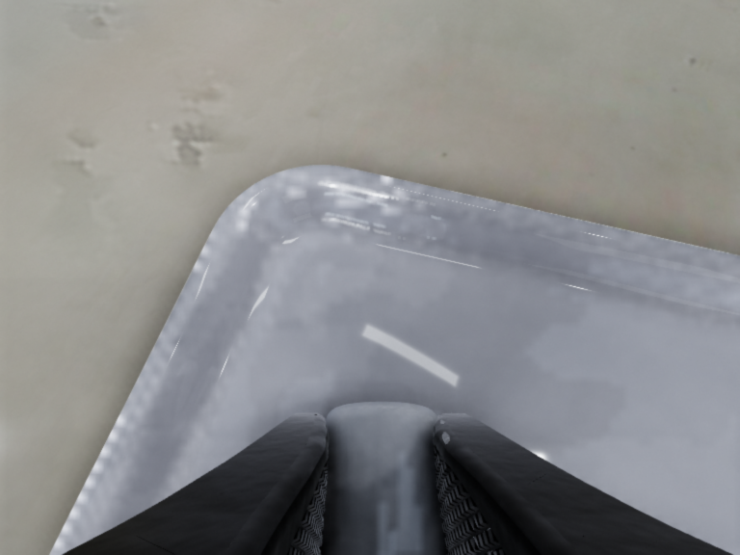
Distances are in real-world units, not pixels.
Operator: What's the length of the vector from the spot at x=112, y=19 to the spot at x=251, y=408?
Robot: It comes to 15.9 centimeters.
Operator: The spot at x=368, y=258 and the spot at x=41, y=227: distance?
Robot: That's roughly 9.5 centimeters.
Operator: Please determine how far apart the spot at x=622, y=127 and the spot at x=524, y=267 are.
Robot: roughly 6.9 centimeters
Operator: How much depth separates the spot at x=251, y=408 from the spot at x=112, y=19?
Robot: by 5.8 centimeters
